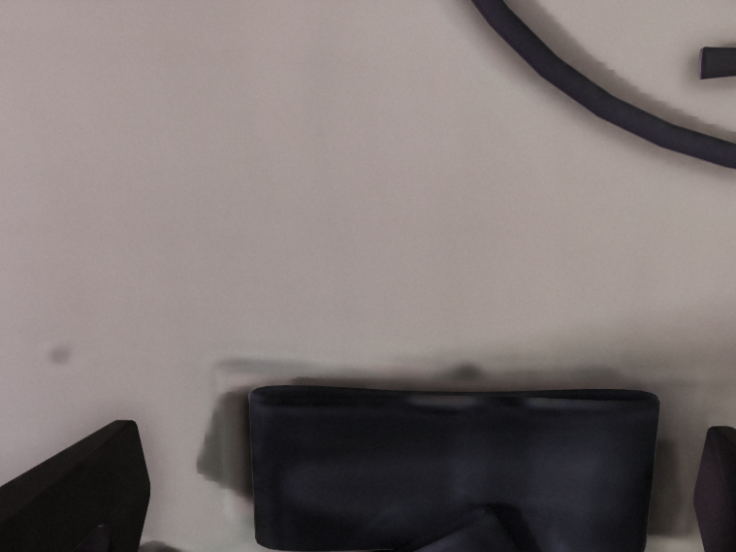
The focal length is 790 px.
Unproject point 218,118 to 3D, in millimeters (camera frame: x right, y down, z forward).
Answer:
(-21, -22, 110)

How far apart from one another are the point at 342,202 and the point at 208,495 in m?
0.052

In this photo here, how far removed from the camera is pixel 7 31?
0.356 ft

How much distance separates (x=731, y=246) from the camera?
109 millimetres

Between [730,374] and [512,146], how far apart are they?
0.151ft

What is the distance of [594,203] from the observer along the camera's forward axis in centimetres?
10.9

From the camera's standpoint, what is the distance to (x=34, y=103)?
0.364 ft

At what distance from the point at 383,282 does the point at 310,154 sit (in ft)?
0.069

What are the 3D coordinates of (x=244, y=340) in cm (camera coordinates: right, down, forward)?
(-1.8, 1.0, 11.7)

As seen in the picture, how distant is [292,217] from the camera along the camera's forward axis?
11.2cm

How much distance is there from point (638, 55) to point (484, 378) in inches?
1.95

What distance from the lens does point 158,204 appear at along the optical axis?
0.113 metres

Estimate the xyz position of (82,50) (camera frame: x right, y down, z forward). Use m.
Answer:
(-0.039, -0.031, 0.109)

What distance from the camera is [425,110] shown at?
10.7cm

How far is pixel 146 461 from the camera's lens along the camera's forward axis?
123mm

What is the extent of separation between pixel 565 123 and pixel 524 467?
49 millimetres

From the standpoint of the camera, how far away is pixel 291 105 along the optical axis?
108 millimetres
